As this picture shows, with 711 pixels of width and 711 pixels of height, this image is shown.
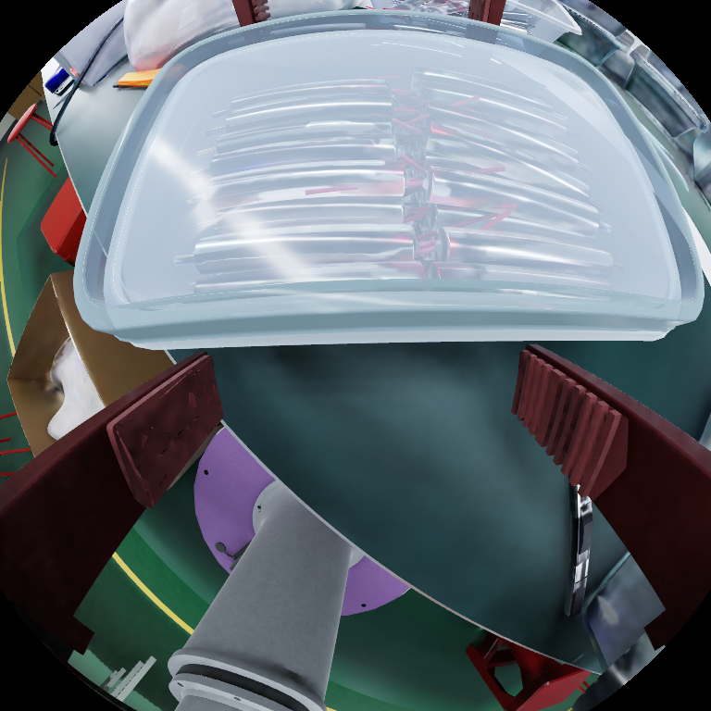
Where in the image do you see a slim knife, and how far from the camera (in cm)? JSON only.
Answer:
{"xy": [576, 566], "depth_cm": 9.3}

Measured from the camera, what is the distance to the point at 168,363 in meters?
0.60

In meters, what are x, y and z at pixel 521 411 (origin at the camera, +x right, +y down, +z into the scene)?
(0.048, 0.016, 0.075)

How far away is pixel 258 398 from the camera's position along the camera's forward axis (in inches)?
4.41

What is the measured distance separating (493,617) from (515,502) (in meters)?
0.08

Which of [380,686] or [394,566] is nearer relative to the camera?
[394,566]

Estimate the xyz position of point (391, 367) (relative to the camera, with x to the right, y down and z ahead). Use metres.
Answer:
(0.014, 0.005, 0.111)

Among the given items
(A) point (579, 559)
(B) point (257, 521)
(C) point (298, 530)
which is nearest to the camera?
(A) point (579, 559)

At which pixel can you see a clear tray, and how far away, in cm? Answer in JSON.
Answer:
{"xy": [467, 333], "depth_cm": 5.4}

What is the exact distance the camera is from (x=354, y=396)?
0.11 m

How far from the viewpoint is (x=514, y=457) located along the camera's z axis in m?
0.11

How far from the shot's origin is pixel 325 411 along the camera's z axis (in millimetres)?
111

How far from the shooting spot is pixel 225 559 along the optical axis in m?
0.53

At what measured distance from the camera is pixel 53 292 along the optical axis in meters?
0.48

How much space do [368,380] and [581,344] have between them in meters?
0.10

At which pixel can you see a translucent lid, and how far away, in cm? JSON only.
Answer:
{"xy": [313, 126], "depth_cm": 5.6}

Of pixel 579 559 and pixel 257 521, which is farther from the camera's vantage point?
pixel 257 521

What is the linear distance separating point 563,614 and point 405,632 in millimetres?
1150

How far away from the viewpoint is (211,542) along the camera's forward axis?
21.13 inches

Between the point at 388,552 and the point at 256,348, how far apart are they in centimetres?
10.3
